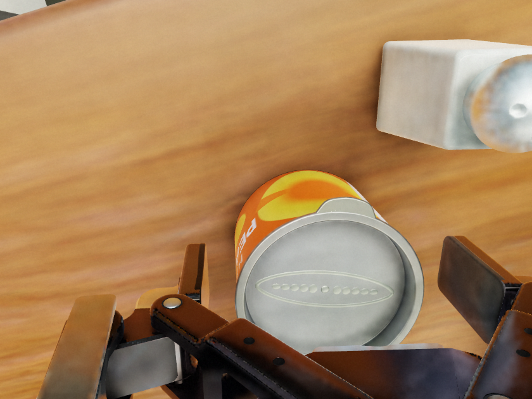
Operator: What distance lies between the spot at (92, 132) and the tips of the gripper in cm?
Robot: 10.6
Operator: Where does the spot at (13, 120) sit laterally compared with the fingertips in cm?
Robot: 12.5 left
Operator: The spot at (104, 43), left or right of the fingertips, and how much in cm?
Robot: 8.4 left
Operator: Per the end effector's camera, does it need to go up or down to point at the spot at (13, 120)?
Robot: up
